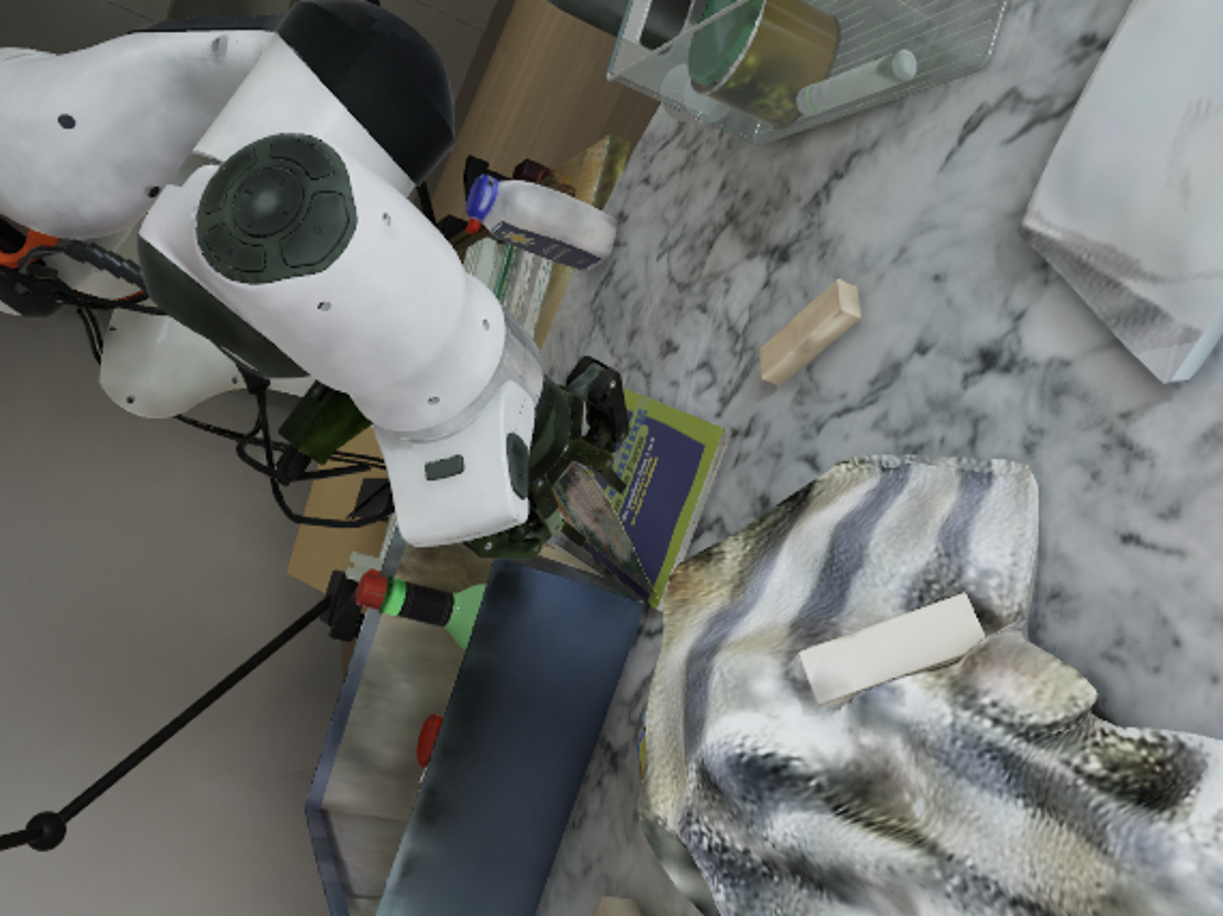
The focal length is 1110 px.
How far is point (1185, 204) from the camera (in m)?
0.443
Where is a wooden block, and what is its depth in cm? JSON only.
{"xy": [822, 329], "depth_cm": 65.5}
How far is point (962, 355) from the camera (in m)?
0.559
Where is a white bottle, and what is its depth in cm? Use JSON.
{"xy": [526, 224], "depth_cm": 99.9}
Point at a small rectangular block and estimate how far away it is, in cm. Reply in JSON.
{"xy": [906, 638], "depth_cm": 47.9}
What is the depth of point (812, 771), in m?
0.482
